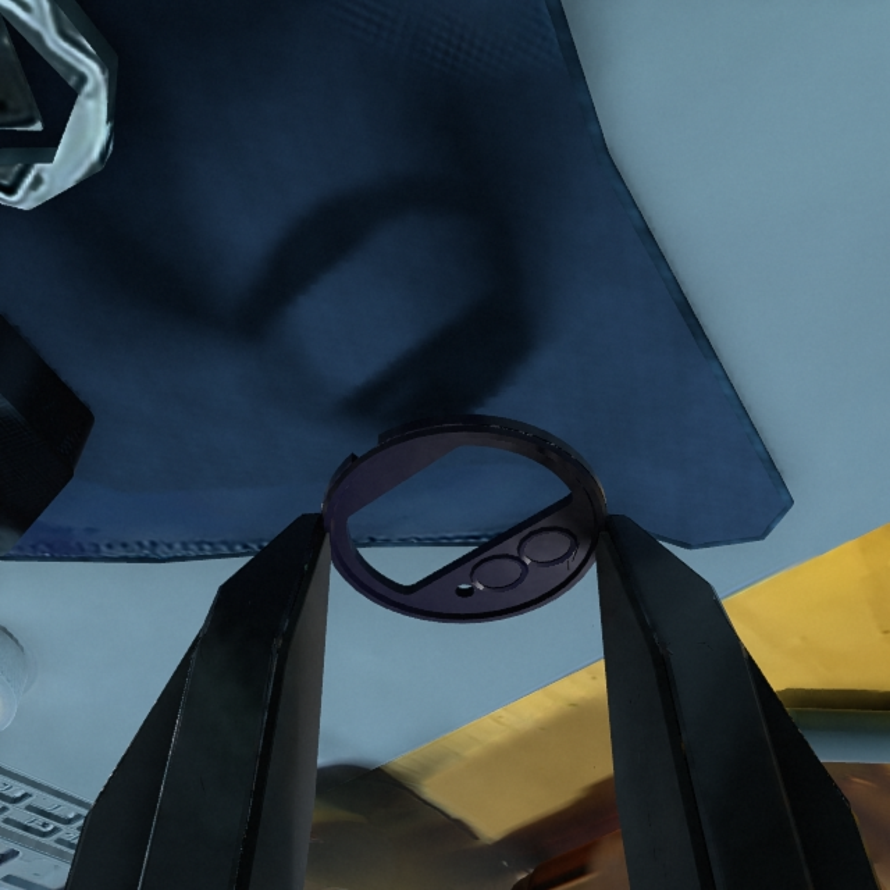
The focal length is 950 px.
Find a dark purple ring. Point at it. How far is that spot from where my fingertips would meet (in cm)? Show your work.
Where the fingertips would meet: pixel (463, 526), depth ≈ 11.6 cm
Dark purple ring: pixel (494, 570), depth ≈ 11.9 cm
Ahead = object depth - fingertip depth = 11.9 - 11.6 = 0.3 cm
Right of the fingertips ≈ 0.4 cm
Down from the fingertips ≈ 0.6 cm
Straight-line distance = √(ahead² + right² + down²) = √(0.3² + 0.4² + 0.6²) = 0.8 cm
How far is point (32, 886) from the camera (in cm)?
23.5
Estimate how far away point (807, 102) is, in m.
0.108
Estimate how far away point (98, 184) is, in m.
0.109
